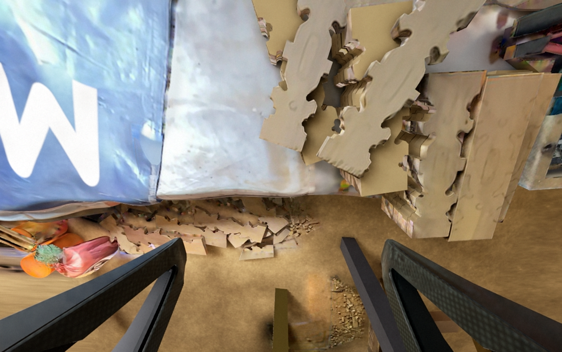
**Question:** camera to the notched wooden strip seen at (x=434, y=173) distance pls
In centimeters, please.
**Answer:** 27.1 cm

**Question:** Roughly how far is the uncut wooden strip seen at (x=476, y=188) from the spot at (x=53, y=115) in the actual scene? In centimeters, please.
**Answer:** 68.0 cm

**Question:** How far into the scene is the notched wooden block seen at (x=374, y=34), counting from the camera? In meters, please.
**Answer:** 0.219 m

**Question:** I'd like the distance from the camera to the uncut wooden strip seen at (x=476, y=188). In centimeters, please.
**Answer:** 27.8 cm

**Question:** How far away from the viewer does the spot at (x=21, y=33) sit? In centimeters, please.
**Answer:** 29.5 cm

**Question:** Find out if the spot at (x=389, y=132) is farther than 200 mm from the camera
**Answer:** yes

